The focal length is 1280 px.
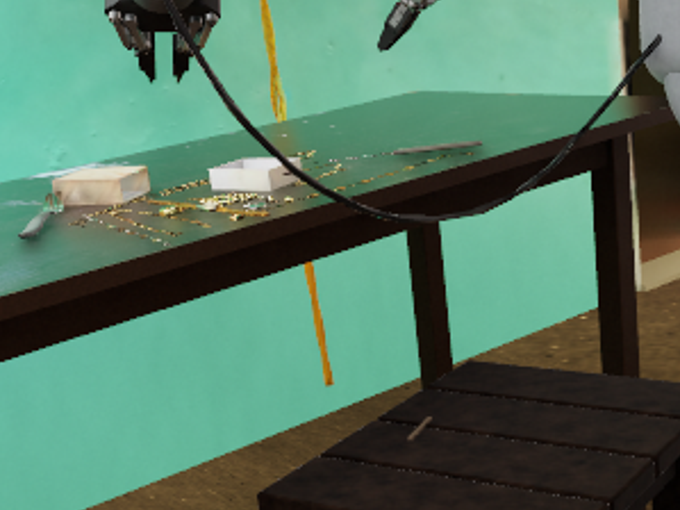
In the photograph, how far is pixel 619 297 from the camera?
1.905 metres

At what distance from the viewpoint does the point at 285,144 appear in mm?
1794

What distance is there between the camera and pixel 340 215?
4.456 feet

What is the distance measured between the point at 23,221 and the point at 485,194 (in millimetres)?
597

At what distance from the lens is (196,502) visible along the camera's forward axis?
232.0 cm

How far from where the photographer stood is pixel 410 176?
1.446m

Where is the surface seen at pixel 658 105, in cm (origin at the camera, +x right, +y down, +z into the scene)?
(44.5, -20.8, 177.7)

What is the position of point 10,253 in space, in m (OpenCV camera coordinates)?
(-0.320, 0.000, 1.269)

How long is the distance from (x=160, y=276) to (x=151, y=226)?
0.055 meters

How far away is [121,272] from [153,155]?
2.174 ft

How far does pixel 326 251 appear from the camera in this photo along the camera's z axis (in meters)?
1.500

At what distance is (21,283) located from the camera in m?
1.139

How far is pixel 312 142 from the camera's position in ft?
5.865

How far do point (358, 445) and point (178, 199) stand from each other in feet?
1.154

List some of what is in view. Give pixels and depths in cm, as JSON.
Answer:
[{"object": "stool", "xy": [508, 429], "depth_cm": 133.6}, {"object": "cream box sleeve", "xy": [76, 187], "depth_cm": 148.5}, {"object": "small white box tray", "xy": [255, 181], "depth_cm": 145.7}]
